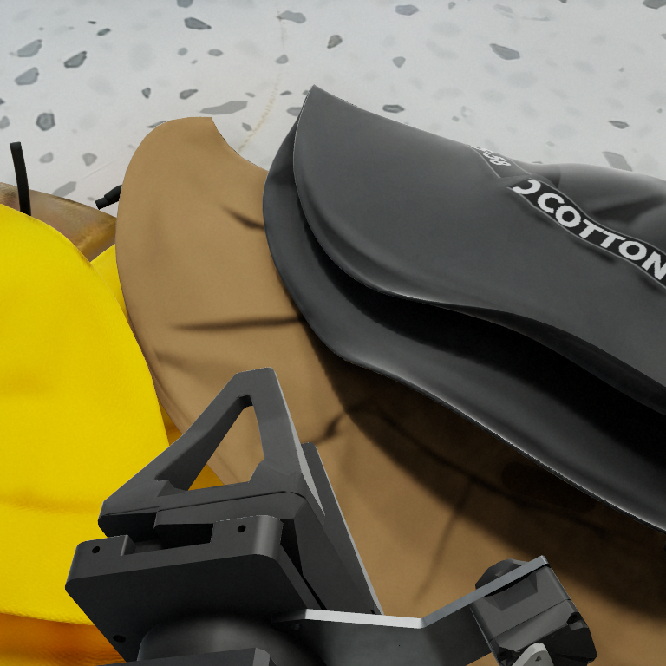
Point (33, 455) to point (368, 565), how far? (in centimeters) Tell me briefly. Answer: About 14.5 cm, straight-line.
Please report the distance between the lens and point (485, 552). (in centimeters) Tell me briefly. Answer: 54.1 cm.
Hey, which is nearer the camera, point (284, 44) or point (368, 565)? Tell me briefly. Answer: Point (368, 565) is nearer.
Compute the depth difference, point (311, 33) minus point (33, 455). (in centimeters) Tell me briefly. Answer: 30.1 cm, approximately.
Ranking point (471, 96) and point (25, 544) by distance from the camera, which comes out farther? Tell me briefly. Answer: Point (471, 96) is the more distant one.
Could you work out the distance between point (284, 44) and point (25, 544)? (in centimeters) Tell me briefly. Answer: roughly 41.6 cm
